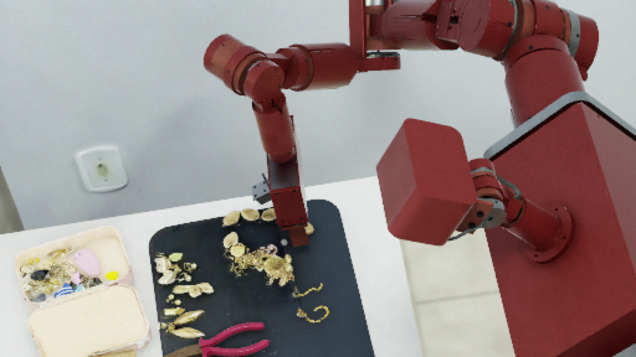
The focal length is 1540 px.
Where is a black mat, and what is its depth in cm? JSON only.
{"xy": [312, 257], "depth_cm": 226.4}
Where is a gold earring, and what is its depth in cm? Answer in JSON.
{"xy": [199, 288], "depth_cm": 223.4}
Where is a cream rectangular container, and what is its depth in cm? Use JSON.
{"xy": [114, 321], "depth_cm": 222.8}
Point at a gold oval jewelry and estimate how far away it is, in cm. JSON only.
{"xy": [250, 212], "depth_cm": 231.8}
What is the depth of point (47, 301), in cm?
225.2
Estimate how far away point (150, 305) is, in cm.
227.0
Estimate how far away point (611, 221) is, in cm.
161.8
